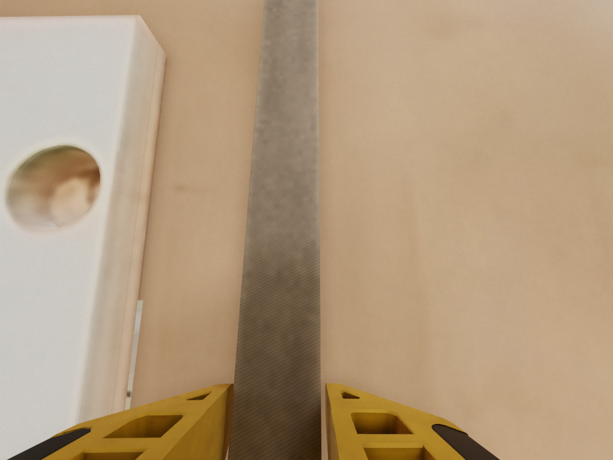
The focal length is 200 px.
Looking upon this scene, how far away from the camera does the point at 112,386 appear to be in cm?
7.5

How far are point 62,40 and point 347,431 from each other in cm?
18.0

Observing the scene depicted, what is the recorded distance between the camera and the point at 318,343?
61 mm

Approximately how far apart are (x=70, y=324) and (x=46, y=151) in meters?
0.071

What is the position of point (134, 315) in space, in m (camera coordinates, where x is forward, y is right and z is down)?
(0.086, -0.075, 0.037)

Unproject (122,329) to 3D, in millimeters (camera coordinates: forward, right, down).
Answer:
(80, -75, 40)

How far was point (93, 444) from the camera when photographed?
0.116 feet

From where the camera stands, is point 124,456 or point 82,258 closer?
point 124,456

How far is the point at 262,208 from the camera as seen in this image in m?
0.071

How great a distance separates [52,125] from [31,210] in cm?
3.6

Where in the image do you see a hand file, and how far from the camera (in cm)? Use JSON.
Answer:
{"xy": [287, 150], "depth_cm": 7.6}

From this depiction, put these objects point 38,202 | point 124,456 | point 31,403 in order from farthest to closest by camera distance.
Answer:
point 38,202, point 31,403, point 124,456

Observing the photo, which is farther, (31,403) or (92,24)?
(92,24)

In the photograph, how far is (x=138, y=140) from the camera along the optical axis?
9.0cm

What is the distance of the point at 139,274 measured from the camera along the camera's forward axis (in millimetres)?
89

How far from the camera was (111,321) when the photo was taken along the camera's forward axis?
7.6 centimetres

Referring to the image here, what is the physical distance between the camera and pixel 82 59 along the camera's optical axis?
88 mm

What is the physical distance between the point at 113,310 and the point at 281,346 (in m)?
0.069
